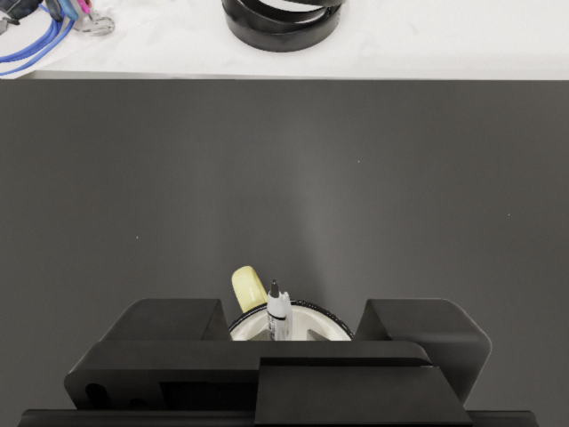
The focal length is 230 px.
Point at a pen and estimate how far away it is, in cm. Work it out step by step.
Location: (284, 325)
Edges: (266, 309), (291, 309)
Span in pixels = 291 - 266 = 25 px
Real span ≈ 1.5 cm
Distance from the camera = focal length · real span / span in pixels = 230 · 1.5 / 25 = 13.8 cm
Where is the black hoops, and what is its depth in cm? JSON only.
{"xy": [260, 41], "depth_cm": 35.1}
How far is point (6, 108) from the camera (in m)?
0.300
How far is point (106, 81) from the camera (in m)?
0.315
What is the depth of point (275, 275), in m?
0.230
